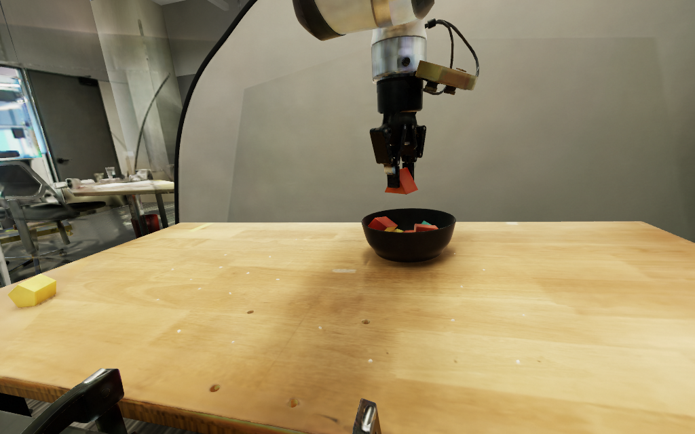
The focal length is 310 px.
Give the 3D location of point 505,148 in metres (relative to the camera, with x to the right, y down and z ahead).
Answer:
(0.480, -0.209, 0.931)

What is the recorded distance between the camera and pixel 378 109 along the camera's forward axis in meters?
0.509

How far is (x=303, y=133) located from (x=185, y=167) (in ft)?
1.882

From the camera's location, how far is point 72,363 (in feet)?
1.105

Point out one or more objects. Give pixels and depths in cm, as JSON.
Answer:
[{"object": "red triangular block", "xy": [408, 188], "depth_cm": 53.2}, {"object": "yellow block", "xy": [26, 298], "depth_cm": 47.2}]

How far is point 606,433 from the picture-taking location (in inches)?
8.65

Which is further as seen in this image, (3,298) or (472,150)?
(472,150)

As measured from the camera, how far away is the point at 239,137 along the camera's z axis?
3.929ft

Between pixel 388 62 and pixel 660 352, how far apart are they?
18.26 inches

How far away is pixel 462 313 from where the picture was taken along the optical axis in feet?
1.235

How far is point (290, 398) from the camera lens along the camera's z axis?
27.0 centimetres

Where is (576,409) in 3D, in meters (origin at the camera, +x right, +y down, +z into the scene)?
(0.179, 0.151, 0.239)

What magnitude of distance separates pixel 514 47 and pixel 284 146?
0.796 meters

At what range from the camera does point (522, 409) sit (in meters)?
0.243

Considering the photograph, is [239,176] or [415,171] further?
[239,176]

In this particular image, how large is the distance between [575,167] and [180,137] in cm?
142.5

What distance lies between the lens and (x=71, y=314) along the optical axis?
1.453 feet

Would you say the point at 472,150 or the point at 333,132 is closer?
the point at 472,150
